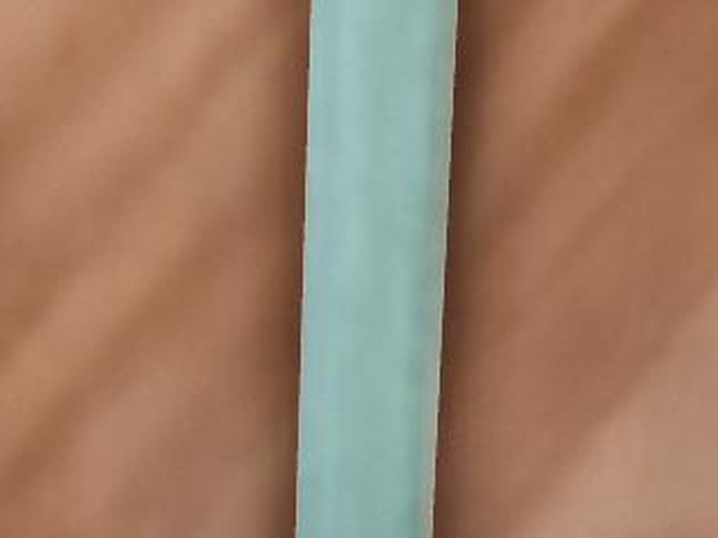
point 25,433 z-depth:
11.4 cm
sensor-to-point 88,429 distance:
11.5 cm
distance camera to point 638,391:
11.7 cm
